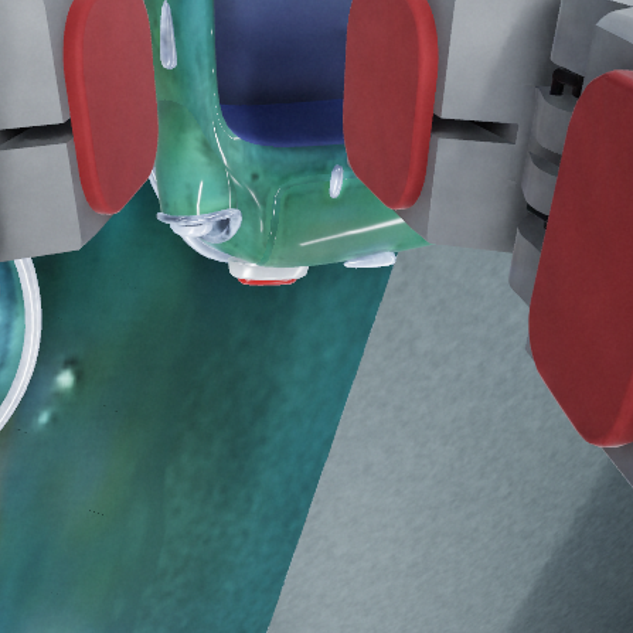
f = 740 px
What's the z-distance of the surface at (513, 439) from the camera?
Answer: 168.5 cm
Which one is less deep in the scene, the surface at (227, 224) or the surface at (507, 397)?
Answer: the surface at (227, 224)
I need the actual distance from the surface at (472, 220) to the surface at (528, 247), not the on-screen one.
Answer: 1.3 cm
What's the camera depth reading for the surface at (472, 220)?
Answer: 10.8 cm
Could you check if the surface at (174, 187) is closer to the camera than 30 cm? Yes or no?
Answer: yes
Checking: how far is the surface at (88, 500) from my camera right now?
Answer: 27.9 cm
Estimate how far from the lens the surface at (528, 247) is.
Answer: 9.7 cm
